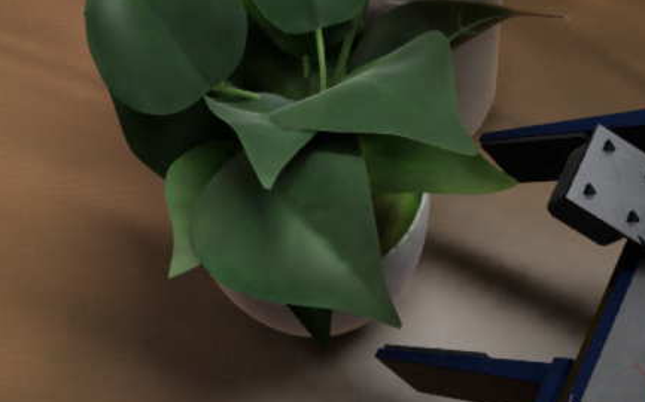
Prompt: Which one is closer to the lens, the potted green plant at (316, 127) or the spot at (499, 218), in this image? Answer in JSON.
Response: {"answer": "potted green plant at (316, 127)"}

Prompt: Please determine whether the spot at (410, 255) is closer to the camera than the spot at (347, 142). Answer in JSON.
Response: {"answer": false}

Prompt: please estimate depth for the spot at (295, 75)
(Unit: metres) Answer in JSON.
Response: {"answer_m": 0.473}

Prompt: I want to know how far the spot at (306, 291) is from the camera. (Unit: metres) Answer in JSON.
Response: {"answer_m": 0.388}

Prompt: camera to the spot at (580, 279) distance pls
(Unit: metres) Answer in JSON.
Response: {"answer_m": 0.554}

